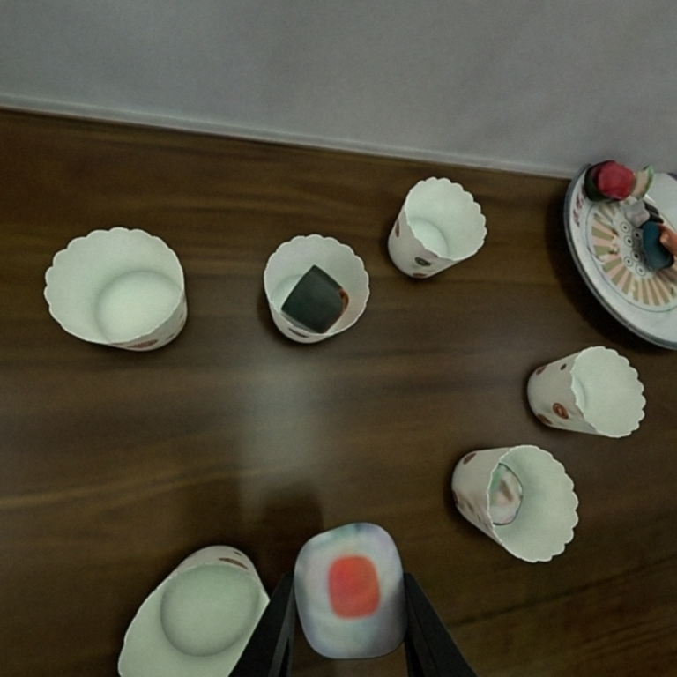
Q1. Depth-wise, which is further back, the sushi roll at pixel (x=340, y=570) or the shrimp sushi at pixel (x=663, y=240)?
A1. the shrimp sushi

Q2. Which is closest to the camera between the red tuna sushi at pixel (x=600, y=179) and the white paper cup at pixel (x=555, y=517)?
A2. the white paper cup

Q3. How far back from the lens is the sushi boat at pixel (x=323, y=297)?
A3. about 18.1 centimetres

